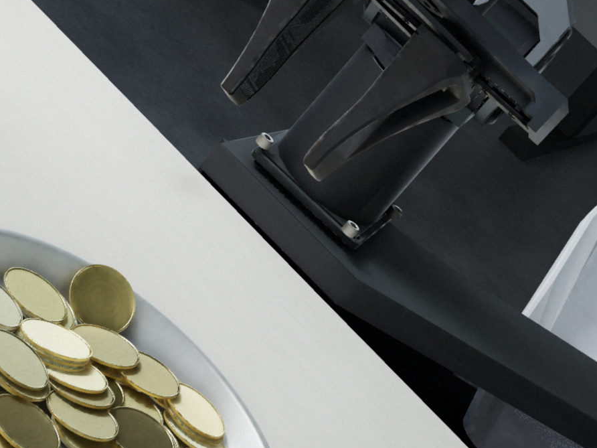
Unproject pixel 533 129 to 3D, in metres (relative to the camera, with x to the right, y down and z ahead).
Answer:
(0.094, -0.038, 0.817)

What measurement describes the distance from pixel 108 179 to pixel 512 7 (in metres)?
0.24

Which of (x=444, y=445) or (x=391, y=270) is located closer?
(x=444, y=445)

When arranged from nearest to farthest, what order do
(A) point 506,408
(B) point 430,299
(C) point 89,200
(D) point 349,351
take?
(C) point 89,200, (D) point 349,351, (B) point 430,299, (A) point 506,408

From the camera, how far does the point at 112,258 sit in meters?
1.00

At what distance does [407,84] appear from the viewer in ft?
2.69

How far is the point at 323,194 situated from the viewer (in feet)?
3.74

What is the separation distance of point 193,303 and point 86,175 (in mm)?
90

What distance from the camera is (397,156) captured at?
113.1 centimetres

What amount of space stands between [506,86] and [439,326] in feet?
1.11

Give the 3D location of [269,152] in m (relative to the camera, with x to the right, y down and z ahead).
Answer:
(-0.016, -0.040, 1.151)

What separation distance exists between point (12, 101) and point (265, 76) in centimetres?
24.2

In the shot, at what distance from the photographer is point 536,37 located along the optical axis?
1.11m

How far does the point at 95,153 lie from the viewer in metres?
1.08

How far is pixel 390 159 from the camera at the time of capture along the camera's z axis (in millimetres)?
1131

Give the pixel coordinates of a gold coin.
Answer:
[17,364]

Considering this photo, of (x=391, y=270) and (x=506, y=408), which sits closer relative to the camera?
(x=391, y=270)

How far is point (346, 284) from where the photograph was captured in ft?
3.69
